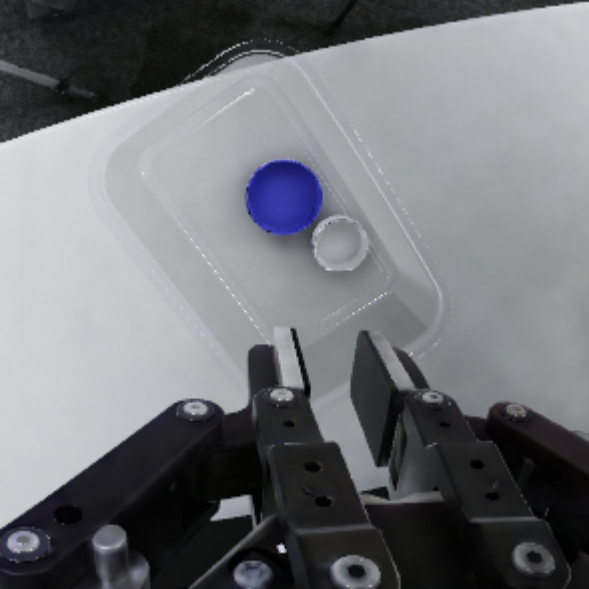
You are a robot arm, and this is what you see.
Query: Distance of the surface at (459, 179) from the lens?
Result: 32.5 centimeters
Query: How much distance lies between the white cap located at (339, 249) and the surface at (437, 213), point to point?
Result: 6.1 centimeters
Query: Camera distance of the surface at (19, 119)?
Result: 111.0 centimeters
